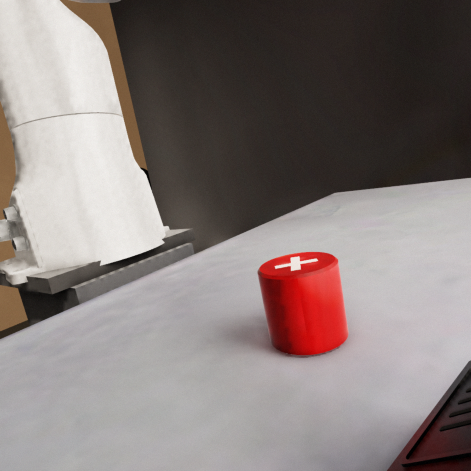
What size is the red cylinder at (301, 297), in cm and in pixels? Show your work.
Real span ≈ 4.0 cm
Edge pixels: (295, 253), (310, 355)
Apparent span = √((310 − 295)² + (355 − 253)²) = 103 px
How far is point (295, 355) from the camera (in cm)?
13.2
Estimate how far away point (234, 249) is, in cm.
32.4
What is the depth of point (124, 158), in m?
0.36
